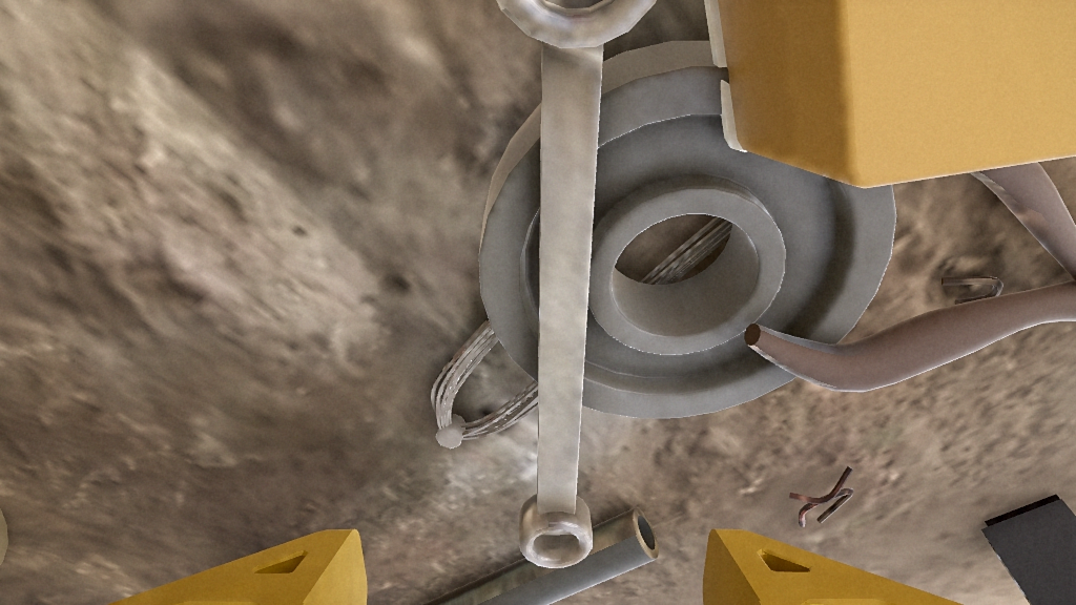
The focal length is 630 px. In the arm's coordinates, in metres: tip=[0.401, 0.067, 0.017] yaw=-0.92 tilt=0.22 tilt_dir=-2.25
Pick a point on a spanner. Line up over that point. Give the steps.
Spanner: pixel (567, 193)
Where the gripper would land: (517, 199)
Offset right in the picture ~ 0.013 m
Offset up in the picture ~ 0.007 m
Picture right, in the arm's axes = (cos(yaw), sin(yaw)) = (cos(-0.92), sin(-0.92)) = (0.606, -0.796)
Picture up, in the arm's axes = (-sin(yaw), cos(yaw)) = (0.796, 0.606)
Move = offset right * picture right + offset up * picture up = 0.013 * (0.606, -0.796) + 0.007 * (0.796, 0.606) = (0.013, -0.006) m
Goal = tip + move = (0.401, 0.067) + (0.013, -0.006) = (0.414, 0.061) m
Length of the move = sqrt(0.013**2 + (-0.006)**2) = 0.014 m
Already lined up (within 0.02 m)? 0.014 < 0.02, so yes
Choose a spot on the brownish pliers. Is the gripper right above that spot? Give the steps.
Brownish pliers: pixel (877, 366)
Where the gripper would land: (517, 199)
Offset right in the picture ~ 0.114 m
Offset up in the picture ~ -0.057 m
Picture right, in the arm's axes = (cos(yaw), sin(yaw)) = (cos(-0.92), sin(-0.92)) = (0.606, -0.796)
Picture up, in the arm's axes = (-sin(yaw), cos(yaw)) = (0.796, 0.606)
Move = offset right * picture right + offset up * picture up = 0.114 * (0.606, -0.796) + (-0.057) * (0.796, 0.606) = (0.024, -0.125) m
Goal = tip + move = (0.401, 0.067) + (0.024, -0.125) = (0.425, -0.058) m
Length of the move = sqrt(0.024**2 + (-0.125)**2) = 0.127 m
Lined up (within 0.02 m)? 0.127 >= 0.02, so no
